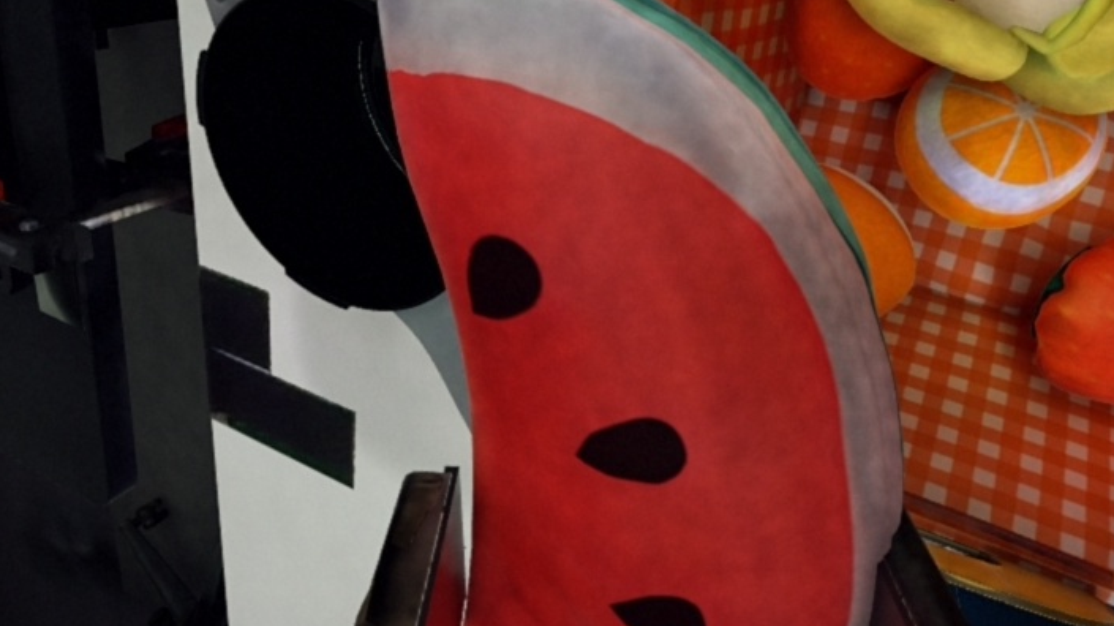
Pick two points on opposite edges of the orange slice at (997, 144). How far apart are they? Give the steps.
Actual size ~ 3.7 cm
Opposite edges: (973, 227), (1014, 90)
Size in pixels = sqrt((1014 - 973)**2 + (227 - 90)**2) = 143 px
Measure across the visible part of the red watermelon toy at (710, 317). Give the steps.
Actual size ~ 4.5 cm
Opposite edges: (460, 343), (875, 300)
Size in pixels = sqrt((875 - 460)**2 + (343 - 300)**2) = 417 px
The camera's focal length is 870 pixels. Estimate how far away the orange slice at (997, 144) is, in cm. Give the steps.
Depth = focal length * actual size / size in pixels = 870 * 3.7 / 143 = 22.5 cm
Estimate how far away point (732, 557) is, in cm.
9.2
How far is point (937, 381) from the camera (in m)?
0.25
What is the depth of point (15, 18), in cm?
42.2
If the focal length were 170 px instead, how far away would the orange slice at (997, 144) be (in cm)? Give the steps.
Depth = focal length * actual size / size in pixels = 170 * 3.7 / 143 = 4.4 cm
